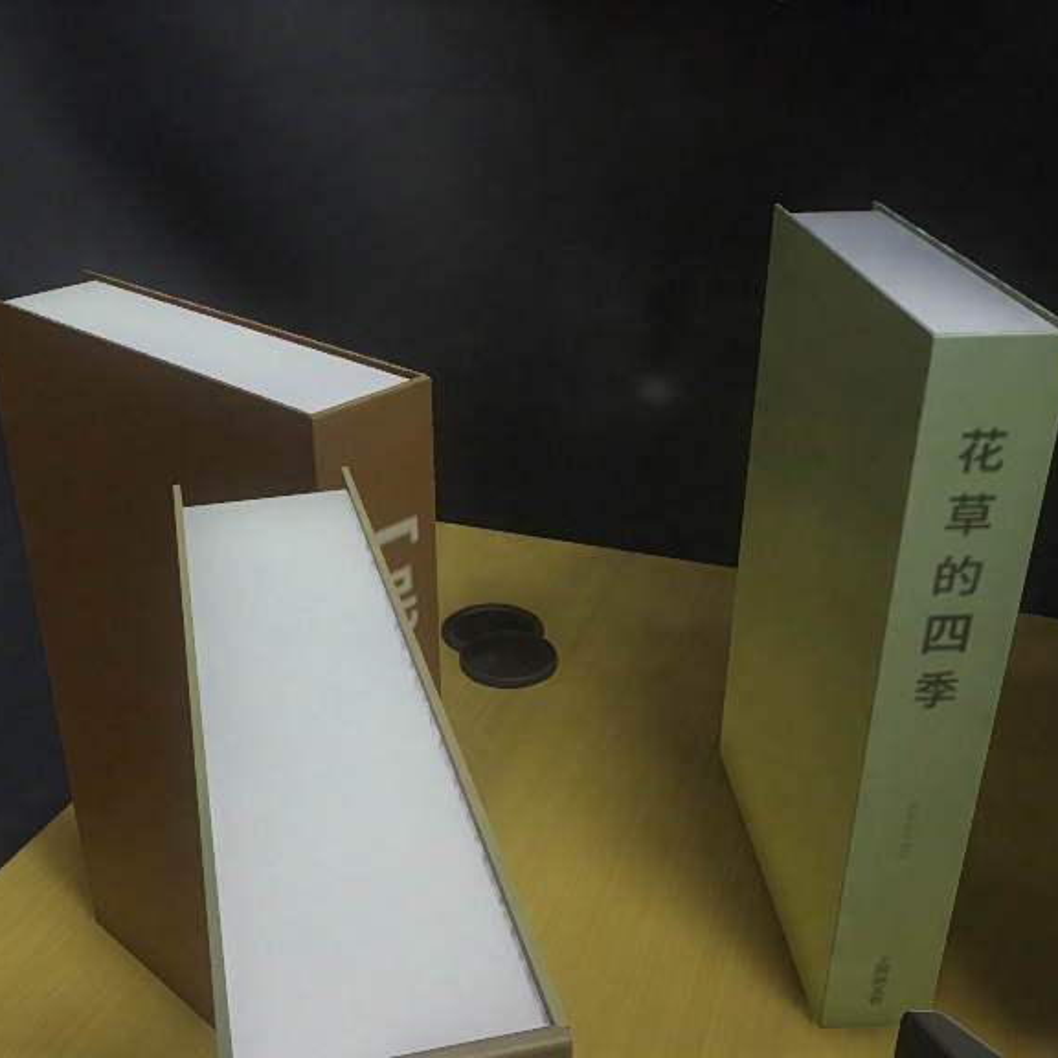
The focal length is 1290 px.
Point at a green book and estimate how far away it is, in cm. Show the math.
Location: (814, 741)
Endpoints: (849, 1028), (929, 235)
Size in the image = √((929 - 849)² + (1028 - 235)²) = 797 px
True size ≈ 28.7 cm
Depth = focal length · true size / size in the image = 1290 · 28.7 / 797 = 46.5 cm
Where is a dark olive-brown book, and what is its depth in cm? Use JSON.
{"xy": [386, 945], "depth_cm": 15.9}
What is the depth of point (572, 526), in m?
0.892
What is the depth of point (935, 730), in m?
0.419
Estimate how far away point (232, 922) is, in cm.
16.3
